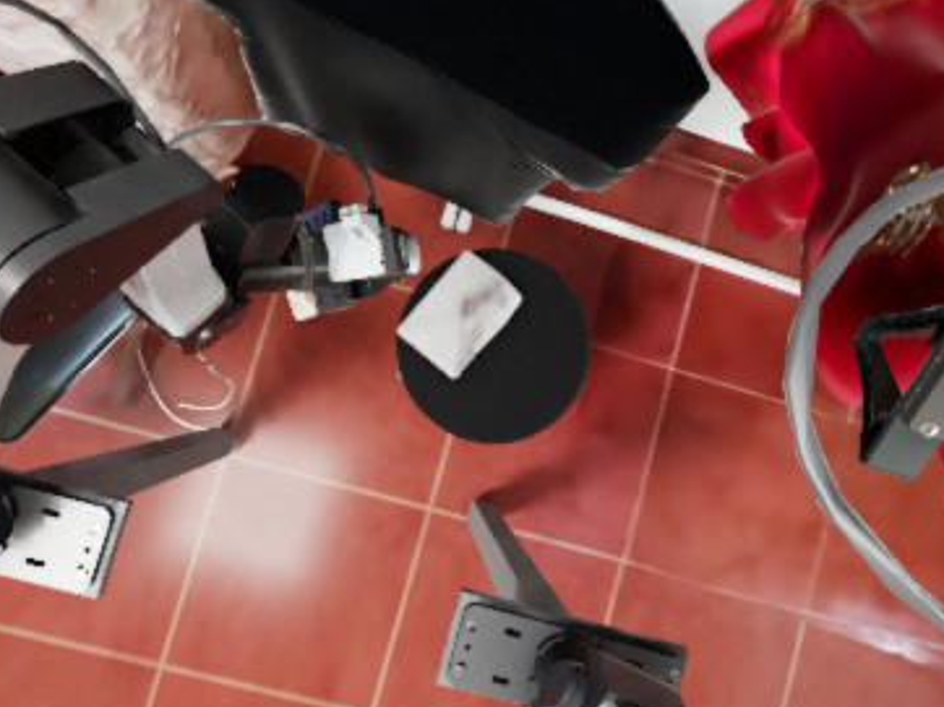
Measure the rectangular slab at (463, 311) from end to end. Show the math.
Actual size ≈ 13.8 cm
Opposite edges: (425, 356), (497, 271)
Size in the image = √((497 - 425)² + (356 - 271)²) = 111 px
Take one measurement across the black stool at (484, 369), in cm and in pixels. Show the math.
Actual size ≈ 24.6 cm
Opposite edges: (435, 424), (565, 281)
Size in the image = √((565 - 435)² + (424 - 281)²) = 193 px
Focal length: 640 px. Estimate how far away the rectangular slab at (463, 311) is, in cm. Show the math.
Depth = focal length × actual size / size in the image = 640 × 13.8 / 111 = 79.6 cm
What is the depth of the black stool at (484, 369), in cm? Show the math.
Depth = focal length × actual size / size in the image = 640 × 24.6 / 193 = 81.6 cm
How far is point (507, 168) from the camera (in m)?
0.64
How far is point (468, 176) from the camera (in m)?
0.71
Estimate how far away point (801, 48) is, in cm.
44.1
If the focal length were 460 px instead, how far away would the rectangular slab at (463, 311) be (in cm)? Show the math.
Depth = focal length × actual size / size in the image = 460 × 13.8 / 111 = 57.2 cm
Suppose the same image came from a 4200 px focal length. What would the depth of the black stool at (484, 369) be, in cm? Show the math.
Depth = focal length × actual size / size in the image = 4200 × 24.6 / 193 = 535.3 cm
